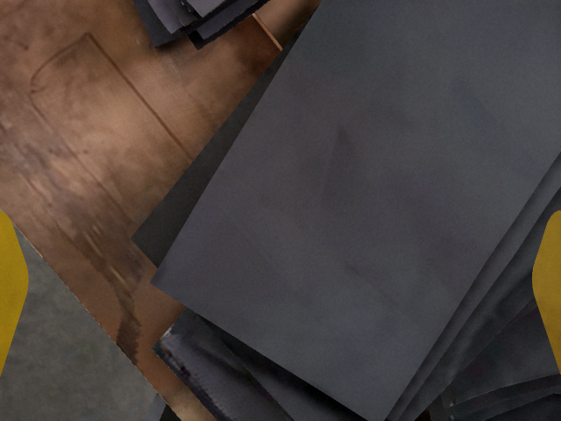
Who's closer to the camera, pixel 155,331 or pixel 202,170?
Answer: pixel 202,170
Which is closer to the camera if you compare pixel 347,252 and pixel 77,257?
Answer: pixel 347,252
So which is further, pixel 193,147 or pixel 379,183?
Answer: pixel 193,147
